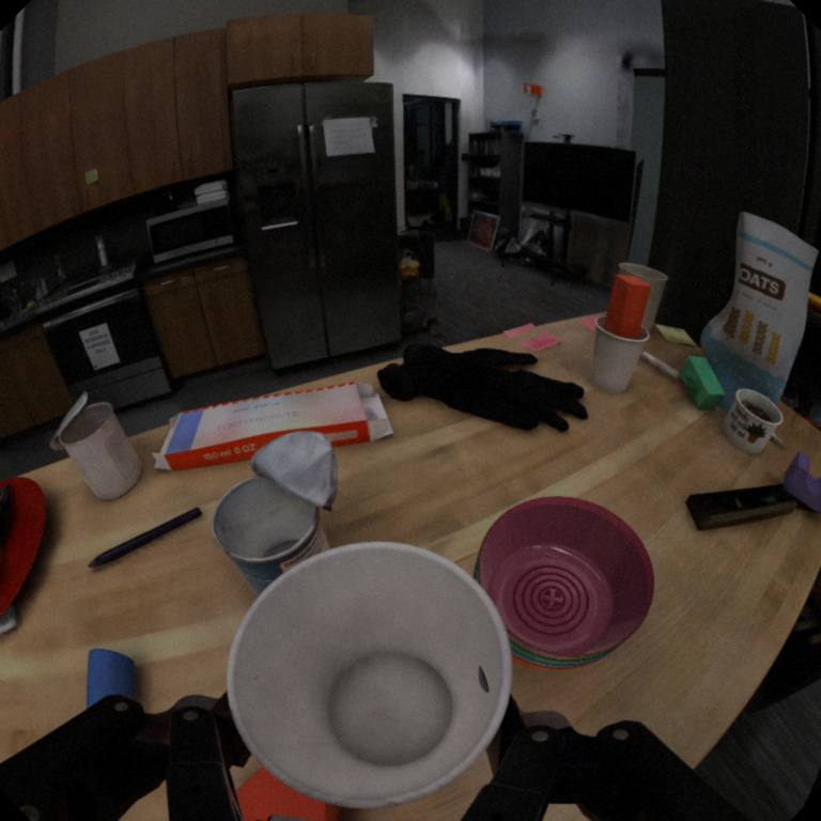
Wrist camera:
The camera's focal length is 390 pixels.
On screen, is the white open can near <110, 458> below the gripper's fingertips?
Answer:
No.
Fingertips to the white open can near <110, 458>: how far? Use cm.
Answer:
The fingertips are 38.4 centimeters from the white open can near <110, 458>.
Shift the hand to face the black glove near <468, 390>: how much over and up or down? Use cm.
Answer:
Slide 8.4 centimeters right and 16.0 centimeters up.
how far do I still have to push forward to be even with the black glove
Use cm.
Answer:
It's 34.4 centimeters.
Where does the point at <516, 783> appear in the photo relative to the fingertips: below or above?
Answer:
The point at <516, 783> appears below the fingertips in the photo.
